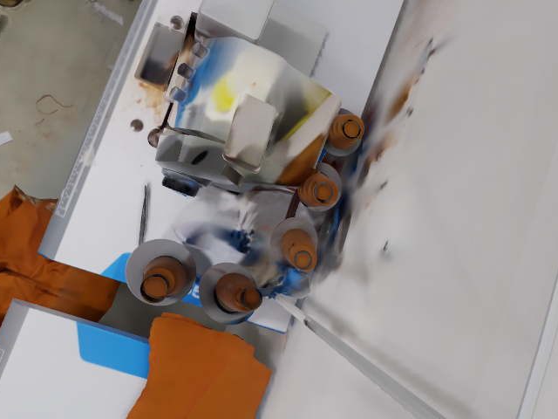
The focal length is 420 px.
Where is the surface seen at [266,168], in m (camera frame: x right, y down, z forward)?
(-0.022, -0.071, 0.733)

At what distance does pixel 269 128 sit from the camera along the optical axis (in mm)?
647

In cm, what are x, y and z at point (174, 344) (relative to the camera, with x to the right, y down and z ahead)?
(-20.8, 26.8, 83.5)

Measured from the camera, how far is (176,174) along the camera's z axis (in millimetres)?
797

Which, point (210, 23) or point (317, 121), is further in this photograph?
point (317, 121)

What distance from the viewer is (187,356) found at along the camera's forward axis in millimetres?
840

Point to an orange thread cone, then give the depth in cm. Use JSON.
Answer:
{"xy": [240, 299], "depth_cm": 66.1}

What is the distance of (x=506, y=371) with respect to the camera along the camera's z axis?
0.372 meters

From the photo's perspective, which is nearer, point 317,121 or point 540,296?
point 540,296

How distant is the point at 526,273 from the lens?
0.393 meters

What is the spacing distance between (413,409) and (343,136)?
0.486 metres

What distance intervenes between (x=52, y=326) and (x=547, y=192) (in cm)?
83.8

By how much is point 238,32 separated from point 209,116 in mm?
145

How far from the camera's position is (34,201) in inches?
41.86

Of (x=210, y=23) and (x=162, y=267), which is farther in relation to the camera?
(x=210, y=23)

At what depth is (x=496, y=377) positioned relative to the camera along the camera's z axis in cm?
38.0

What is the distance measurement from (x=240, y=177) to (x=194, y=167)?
0.074m

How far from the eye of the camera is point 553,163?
1.351 feet
